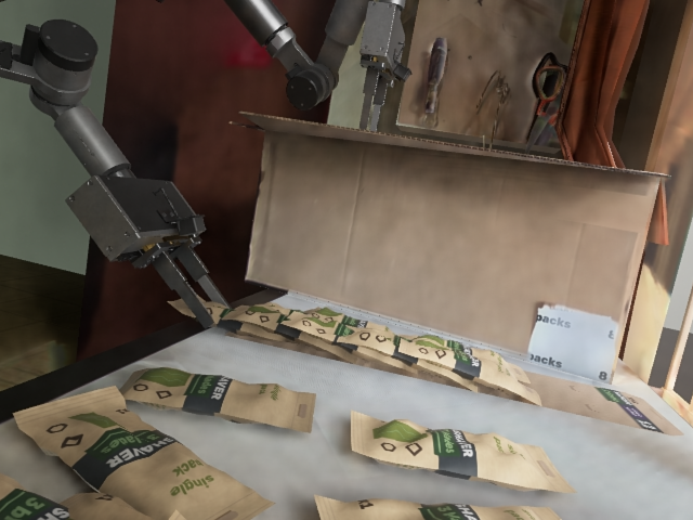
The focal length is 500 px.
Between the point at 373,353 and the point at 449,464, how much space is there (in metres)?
0.200

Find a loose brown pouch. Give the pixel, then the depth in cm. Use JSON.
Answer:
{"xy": [192, 395], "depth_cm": 36.5}

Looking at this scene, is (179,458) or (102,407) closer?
(179,458)

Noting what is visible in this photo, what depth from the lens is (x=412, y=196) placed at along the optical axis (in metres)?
0.718

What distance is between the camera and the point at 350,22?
0.881m

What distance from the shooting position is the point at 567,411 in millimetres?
510

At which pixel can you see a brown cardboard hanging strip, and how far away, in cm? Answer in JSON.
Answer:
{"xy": [636, 408], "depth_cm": 55.6}

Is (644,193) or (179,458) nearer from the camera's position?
(179,458)

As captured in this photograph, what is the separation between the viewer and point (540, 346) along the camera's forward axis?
0.662m

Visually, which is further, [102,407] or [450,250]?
[450,250]

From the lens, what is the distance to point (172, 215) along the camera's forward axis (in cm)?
58.0

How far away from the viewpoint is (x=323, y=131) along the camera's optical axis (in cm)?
73.0

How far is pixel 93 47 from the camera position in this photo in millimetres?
527

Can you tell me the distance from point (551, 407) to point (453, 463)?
21.7 cm

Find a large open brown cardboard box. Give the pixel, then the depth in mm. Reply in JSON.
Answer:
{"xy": [409, 243], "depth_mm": 723}

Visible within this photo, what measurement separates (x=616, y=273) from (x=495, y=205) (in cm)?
16.8

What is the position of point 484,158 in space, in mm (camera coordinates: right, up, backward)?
(184, 135, -674)

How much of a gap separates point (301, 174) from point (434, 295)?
278mm

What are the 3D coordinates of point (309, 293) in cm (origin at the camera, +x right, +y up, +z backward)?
(-5.9, -5.2, -79.5)

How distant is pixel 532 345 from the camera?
66.6 cm
